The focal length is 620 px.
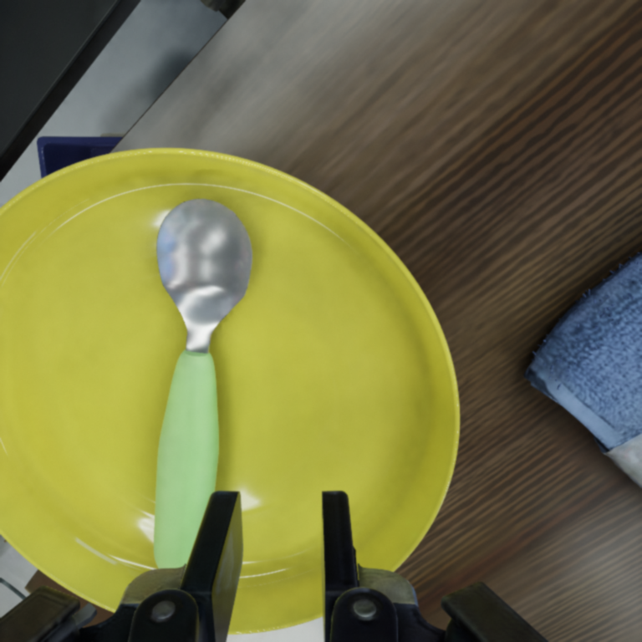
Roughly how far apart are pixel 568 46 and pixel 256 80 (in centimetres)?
12.6

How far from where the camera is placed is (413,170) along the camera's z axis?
0.878 ft

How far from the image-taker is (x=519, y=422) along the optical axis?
301mm

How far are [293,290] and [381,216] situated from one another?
0.261ft

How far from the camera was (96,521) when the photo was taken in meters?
0.254

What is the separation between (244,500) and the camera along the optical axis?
0.242 m

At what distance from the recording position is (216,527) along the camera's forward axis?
0.143 metres

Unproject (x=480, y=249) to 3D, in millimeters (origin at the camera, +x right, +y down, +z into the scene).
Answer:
(71, -32, 276)

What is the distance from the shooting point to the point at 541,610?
335 millimetres

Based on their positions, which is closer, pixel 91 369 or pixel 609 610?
pixel 91 369

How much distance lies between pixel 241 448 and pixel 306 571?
0.060 m

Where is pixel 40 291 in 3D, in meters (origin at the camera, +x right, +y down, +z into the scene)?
(-0.101, -0.011, 0.224)

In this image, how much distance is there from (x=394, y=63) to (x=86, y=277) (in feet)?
0.487

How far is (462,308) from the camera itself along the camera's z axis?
0.935ft

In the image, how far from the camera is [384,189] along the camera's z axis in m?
0.271

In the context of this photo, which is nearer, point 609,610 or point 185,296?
point 185,296

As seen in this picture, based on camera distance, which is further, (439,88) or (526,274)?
(526,274)
